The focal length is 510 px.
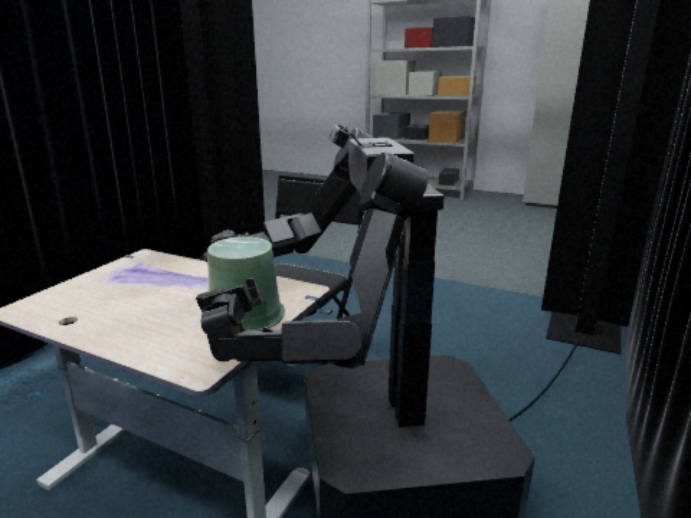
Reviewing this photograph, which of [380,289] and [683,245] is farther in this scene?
[683,245]

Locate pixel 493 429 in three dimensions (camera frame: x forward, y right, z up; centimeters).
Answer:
(155.8, 44.0, -51.2)

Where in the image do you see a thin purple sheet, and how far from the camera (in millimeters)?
[134,272], 1635 millimeters

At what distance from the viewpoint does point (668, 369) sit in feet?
5.018

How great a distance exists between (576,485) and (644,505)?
0.187 meters

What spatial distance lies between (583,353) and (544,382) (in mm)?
347

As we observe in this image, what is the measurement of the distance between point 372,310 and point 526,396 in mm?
1347

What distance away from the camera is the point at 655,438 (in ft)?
5.139

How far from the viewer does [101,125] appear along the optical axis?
261.2 centimetres

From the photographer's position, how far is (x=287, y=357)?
1.014m

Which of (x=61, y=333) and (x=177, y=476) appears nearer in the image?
(x=61, y=333)

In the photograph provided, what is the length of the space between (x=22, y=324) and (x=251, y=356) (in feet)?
2.423

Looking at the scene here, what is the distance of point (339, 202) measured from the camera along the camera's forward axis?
158.3 cm

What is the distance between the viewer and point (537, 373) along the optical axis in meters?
2.268

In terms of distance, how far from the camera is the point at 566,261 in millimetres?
2654

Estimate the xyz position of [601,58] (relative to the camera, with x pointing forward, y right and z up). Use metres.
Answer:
(2.305, 1.116, 0.880)

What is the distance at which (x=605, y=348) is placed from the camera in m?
2.448

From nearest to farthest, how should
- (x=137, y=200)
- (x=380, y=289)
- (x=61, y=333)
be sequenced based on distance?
(x=380, y=289) < (x=61, y=333) < (x=137, y=200)
